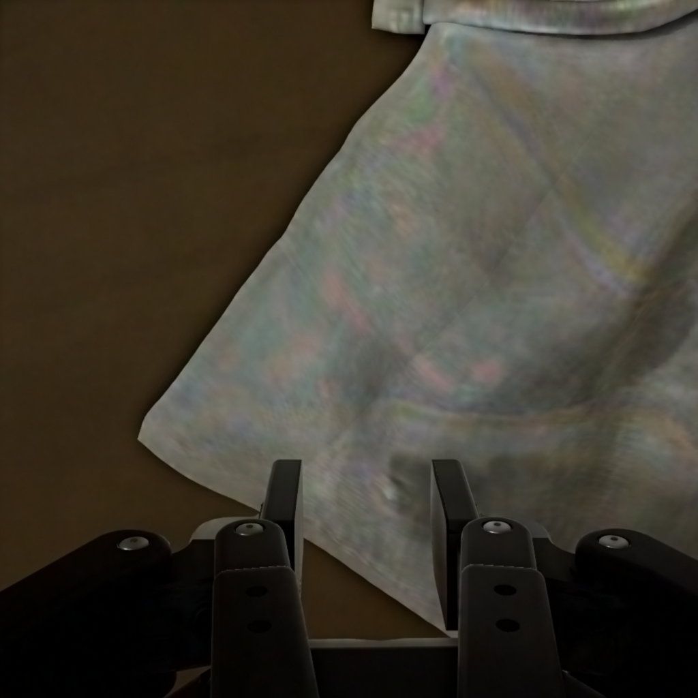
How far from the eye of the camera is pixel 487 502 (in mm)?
201

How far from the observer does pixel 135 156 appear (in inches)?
8.41

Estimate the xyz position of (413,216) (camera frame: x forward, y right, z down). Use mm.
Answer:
(187, 15, -30)

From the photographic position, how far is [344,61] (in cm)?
21.0

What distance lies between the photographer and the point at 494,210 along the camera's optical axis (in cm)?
18.4

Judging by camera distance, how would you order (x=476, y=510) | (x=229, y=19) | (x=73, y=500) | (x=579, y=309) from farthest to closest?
(x=73, y=500), (x=229, y=19), (x=579, y=309), (x=476, y=510)

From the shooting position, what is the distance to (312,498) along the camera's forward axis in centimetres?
22.1

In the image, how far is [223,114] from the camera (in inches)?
8.33

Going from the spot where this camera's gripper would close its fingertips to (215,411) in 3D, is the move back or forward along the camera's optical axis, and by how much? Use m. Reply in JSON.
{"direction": "forward", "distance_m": 0.028}

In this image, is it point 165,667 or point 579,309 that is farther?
point 579,309

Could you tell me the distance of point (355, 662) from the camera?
106 millimetres

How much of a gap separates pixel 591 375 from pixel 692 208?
0.04 metres

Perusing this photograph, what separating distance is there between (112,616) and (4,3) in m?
0.16

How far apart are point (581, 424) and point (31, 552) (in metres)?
0.15

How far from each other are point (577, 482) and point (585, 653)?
0.07 meters

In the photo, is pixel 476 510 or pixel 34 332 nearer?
pixel 476 510

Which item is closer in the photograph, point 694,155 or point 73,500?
point 694,155

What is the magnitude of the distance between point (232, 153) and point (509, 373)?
92 millimetres

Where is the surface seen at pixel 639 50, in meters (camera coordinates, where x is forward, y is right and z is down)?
(0.186, 0.066, -0.068)

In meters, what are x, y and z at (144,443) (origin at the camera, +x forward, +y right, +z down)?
(0.220, -0.055, 0.025)

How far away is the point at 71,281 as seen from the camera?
0.718 ft

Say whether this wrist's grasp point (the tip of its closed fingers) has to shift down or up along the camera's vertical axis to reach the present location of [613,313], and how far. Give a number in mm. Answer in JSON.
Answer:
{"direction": "up", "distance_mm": 43}

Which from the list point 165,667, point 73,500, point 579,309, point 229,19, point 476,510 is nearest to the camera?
point 165,667

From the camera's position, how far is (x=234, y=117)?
0.21 m

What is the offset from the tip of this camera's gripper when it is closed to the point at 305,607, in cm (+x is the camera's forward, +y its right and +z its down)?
(4.7, -1.7, 3.8)

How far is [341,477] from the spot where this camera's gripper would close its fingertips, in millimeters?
27

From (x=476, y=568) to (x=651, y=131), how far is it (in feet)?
0.37
